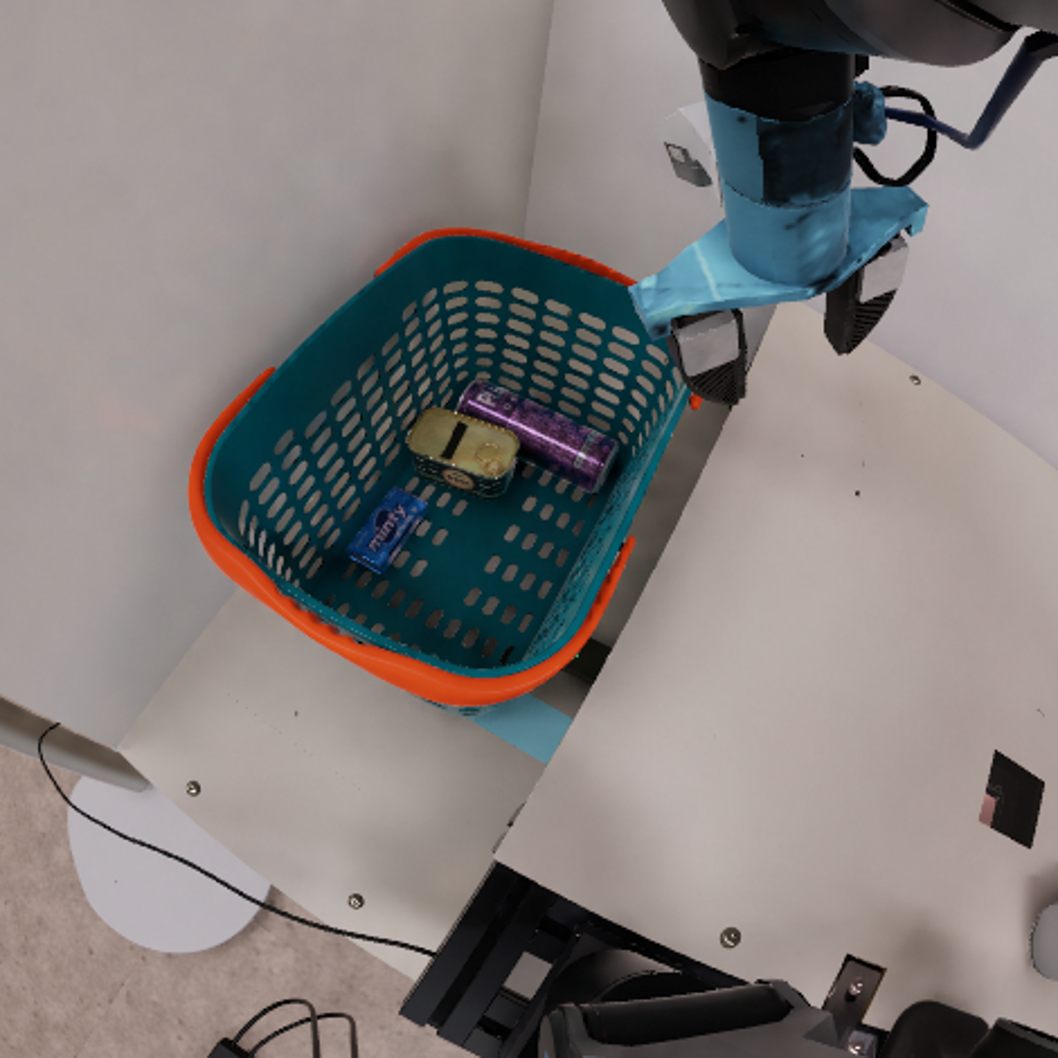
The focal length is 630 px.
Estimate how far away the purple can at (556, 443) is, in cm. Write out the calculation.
Physical size ≈ 15.9 cm
Edge pixels: (461, 396), (609, 470)
Apparent size = sqrt((609 - 461)^2 + (470 - 396)^2) = 165 px
Distance from the camera = focal length * physical size / apparent size = 630 * 15.9 / 165 = 60.7 cm
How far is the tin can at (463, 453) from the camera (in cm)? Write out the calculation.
Physical size ≈ 10.4 cm
Edge pixels: (407, 435), (513, 470)
Apparent size = sqrt((513 - 407)^2 + (470 - 435)^2) = 112 px
Distance from the camera = focal length * physical size / apparent size = 630 * 10.4 / 112 = 58.5 cm
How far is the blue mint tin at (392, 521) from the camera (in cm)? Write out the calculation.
Physical size ≈ 8.0 cm
Edge pixels: (362, 565), (411, 495)
Apparent size = sqrt((411 - 362)^2 + (565 - 495)^2) = 85 px
Distance from the camera = focal length * physical size / apparent size = 630 * 8.0 / 85 = 59.3 cm
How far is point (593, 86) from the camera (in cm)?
51.0
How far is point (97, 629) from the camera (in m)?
0.377
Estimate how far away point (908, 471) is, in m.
0.484
